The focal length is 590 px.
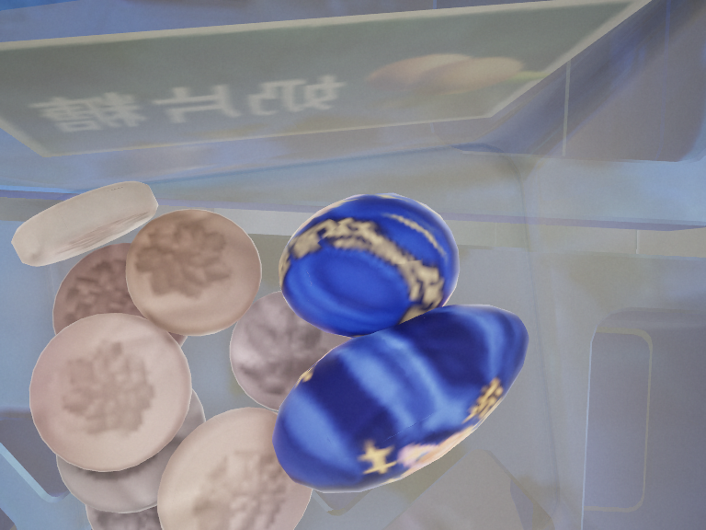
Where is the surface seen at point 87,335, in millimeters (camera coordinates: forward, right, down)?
(175, -78, 21)

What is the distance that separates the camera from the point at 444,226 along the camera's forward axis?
0.174 meters

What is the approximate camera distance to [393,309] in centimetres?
15.7

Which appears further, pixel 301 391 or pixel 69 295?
pixel 69 295

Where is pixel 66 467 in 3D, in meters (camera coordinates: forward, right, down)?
(0.181, -0.087, 0.062)

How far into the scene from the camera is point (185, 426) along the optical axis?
0.607 ft

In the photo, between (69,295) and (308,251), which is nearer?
(308,251)

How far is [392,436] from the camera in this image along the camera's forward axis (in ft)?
0.486

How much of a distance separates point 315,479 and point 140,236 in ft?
0.294

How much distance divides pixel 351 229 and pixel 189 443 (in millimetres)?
80

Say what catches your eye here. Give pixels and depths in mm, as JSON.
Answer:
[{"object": "round candy", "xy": [78, 220], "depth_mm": 160}, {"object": "blue egg", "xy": [378, 420], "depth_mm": 147}]

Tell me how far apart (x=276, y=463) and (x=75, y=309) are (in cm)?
8.0

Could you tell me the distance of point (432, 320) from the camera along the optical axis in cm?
16.0

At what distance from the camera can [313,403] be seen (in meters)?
0.152

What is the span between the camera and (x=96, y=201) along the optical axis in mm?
162

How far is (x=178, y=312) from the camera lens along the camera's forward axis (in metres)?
0.177

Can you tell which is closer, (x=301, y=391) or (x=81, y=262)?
(x=301, y=391)

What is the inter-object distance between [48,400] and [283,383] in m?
0.069
